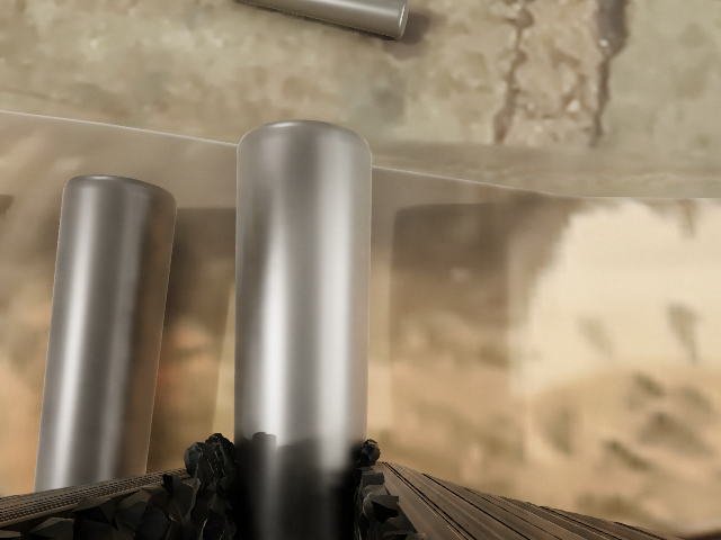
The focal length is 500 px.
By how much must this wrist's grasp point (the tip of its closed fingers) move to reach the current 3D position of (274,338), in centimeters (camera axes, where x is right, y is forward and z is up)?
(-0.3, -0.9, 2.4)

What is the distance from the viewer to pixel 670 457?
3.45 inches

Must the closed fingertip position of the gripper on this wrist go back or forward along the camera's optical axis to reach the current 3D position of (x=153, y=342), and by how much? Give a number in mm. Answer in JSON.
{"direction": "forward", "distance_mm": 18}

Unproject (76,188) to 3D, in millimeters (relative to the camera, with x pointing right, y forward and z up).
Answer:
(-46, 82, 13)

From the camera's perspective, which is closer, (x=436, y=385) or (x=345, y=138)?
(x=345, y=138)

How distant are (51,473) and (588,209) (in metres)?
0.10

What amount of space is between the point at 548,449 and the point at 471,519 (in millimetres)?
74

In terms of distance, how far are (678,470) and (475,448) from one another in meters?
0.04

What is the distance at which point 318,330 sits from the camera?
0.06m

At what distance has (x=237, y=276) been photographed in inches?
2.47

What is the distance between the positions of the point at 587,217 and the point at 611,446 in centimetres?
4.2

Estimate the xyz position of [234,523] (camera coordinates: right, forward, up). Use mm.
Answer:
(-14, 57, -29)

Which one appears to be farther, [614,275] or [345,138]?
[614,275]

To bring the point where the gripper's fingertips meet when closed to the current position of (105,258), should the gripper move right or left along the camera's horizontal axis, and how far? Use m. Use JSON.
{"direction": "left", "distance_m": 0.033}

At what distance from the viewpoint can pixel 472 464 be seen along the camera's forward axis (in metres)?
0.09

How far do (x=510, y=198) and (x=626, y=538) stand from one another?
8.6 centimetres

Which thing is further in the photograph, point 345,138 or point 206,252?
point 206,252

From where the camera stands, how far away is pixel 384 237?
10.0cm

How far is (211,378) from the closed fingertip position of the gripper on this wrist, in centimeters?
3.5

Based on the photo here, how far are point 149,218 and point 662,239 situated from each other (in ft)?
0.30

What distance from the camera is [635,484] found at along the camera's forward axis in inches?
3.43

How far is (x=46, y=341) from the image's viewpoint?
9.4cm

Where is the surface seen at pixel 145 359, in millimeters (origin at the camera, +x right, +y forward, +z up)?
(-35, 82, -15)

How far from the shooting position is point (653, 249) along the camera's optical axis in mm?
94

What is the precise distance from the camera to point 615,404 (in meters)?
0.09
